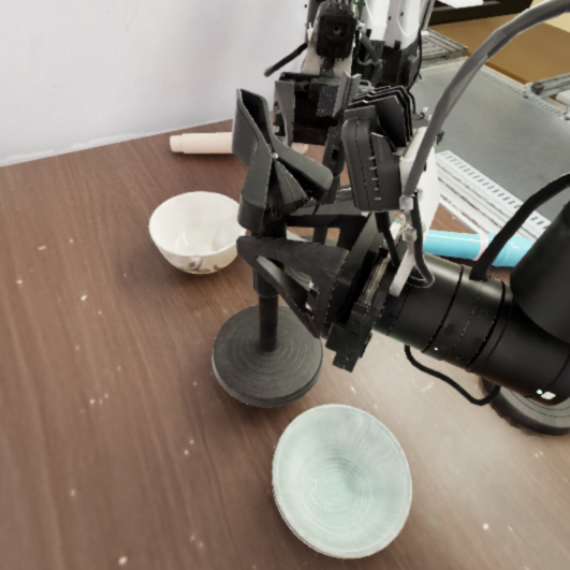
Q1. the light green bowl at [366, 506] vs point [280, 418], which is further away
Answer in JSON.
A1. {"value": "point [280, 418]"}

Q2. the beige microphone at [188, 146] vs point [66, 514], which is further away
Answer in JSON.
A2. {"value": "beige microphone at [188, 146]"}

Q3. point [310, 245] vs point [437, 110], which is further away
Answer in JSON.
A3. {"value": "point [310, 245]"}

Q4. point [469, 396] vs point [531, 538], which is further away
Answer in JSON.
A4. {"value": "point [531, 538]"}

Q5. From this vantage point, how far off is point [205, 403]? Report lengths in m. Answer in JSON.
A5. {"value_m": 0.380}

